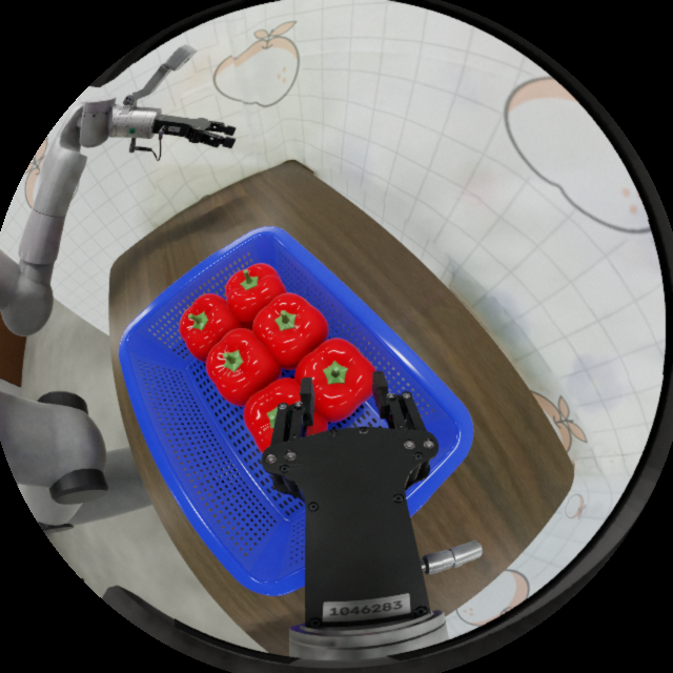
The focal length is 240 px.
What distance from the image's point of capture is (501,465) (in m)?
0.256

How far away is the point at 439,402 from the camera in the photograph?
0.642 ft

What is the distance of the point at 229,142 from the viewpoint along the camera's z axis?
10.94 inches

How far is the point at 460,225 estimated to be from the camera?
1.109ft

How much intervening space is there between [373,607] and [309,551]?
0.110 feet

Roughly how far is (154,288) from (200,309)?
0.267 m

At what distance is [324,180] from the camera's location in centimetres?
54.7

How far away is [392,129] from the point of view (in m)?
0.296

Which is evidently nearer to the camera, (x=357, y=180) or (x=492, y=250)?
(x=492, y=250)

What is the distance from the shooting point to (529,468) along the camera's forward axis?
0.812 ft

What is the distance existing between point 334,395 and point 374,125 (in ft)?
1.459

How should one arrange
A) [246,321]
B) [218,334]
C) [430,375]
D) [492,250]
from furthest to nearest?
[492,250], [246,321], [218,334], [430,375]

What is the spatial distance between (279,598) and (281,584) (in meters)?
0.159

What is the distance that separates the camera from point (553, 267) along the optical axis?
0.231 m

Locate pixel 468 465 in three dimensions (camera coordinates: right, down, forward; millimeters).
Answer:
(178, 174, 262)

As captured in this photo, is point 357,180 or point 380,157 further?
point 357,180

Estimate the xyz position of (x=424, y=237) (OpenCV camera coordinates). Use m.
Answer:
(0.171, -0.193, 0.425)
